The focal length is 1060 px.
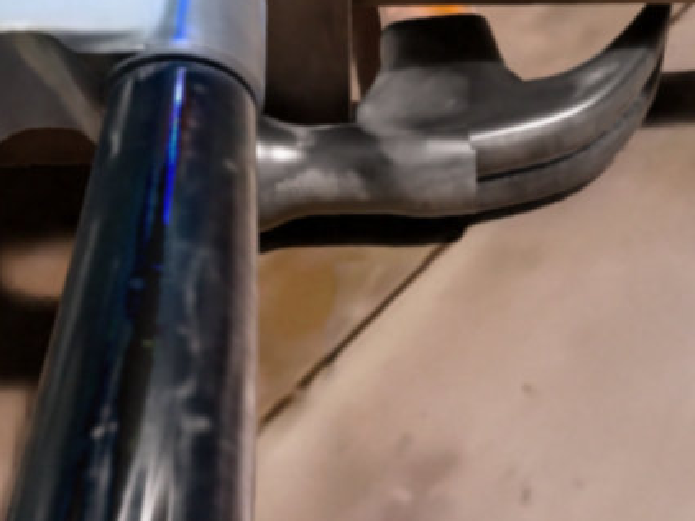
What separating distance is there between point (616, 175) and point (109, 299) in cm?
15.7

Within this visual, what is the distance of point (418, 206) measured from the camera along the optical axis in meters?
0.241

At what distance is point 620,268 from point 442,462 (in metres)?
0.064

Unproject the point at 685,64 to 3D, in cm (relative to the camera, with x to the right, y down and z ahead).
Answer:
(9.0, -5.2, 28.4)

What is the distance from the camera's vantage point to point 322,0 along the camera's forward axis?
0.223 metres

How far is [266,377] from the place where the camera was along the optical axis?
23.1 centimetres

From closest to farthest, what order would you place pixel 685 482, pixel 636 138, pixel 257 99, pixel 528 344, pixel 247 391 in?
1. pixel 247 391
2. pixel 257 99
3. pixel 685 482
4. pixel 528 344
5. pixel 636 138

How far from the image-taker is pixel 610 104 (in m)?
0.241

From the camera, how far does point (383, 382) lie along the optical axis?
226 millimetres

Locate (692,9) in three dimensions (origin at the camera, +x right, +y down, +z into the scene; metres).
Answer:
(0.097, -0.071, 0.300)

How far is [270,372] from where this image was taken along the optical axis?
232mm

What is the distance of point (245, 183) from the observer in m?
0.160

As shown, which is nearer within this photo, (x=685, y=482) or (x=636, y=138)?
(x=685, y=482)

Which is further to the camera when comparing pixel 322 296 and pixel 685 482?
pixel 322 296

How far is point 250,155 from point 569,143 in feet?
0.332

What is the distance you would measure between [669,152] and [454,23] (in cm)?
6.2

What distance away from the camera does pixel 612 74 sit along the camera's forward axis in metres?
0.243

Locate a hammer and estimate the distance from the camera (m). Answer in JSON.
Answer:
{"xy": [419, 112], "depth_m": 0.241}
